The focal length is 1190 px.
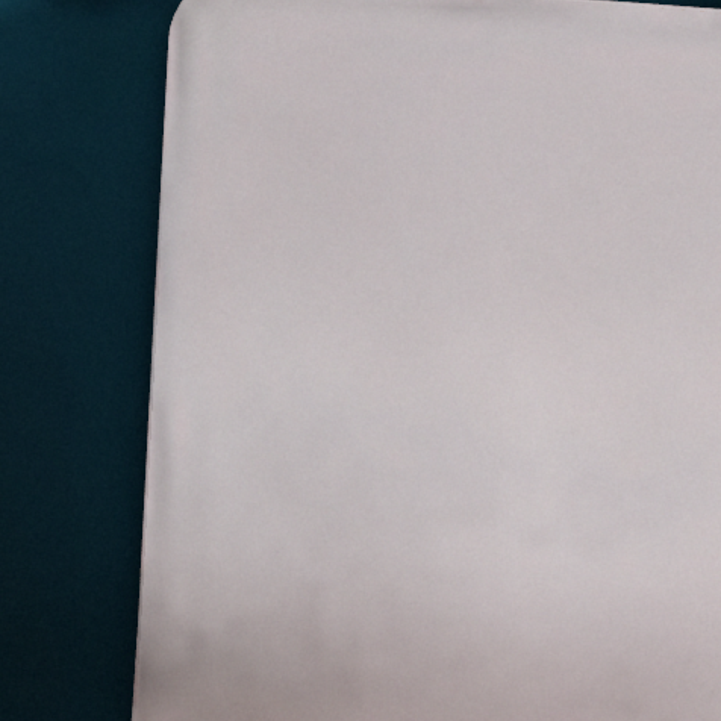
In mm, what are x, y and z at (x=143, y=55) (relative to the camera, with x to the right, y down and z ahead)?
(-32, -44, 179)

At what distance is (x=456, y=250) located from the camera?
0.584 feet

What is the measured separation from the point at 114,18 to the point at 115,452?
64 mm

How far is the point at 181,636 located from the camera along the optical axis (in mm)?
182

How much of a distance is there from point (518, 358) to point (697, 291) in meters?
0.028

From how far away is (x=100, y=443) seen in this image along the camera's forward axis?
0.602 ft

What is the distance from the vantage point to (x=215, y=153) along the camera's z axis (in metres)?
0.177

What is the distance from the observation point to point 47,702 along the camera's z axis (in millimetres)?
186

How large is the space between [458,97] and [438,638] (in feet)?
0.267

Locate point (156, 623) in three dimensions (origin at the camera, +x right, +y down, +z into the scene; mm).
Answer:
(-32, 41, 182)

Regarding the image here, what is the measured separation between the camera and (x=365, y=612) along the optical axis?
0.597 ft

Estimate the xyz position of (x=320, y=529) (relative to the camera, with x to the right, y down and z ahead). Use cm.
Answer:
(-0.6, 2.6, 18.1)

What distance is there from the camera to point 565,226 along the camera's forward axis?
178mm

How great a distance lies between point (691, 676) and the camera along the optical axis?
18.3 centimetres

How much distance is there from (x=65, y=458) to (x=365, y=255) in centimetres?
5.6

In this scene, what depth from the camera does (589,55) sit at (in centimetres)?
17.6
